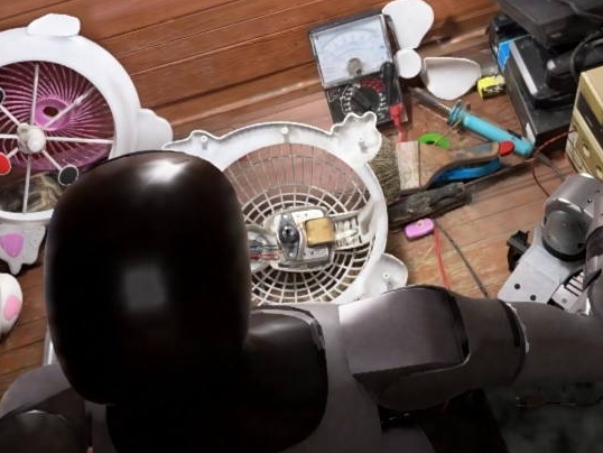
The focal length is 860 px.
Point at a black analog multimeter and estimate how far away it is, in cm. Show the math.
Pixel: (337, 54)
Opposite edges: (324, 91), (397, 73)
Apparent span = sqrt((397 - 324)^2 + (91 - 73)^2) = 75 px
Physical span: about 10.2 cm
Distance from the camera = focal length * physical span / apparent span = 860 * 10.2 / 75 = 117.0 cm
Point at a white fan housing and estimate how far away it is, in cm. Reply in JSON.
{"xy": [291, 227], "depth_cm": 103.8}
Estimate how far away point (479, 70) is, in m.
1.188
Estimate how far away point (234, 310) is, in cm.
44.3
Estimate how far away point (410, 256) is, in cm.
108.4
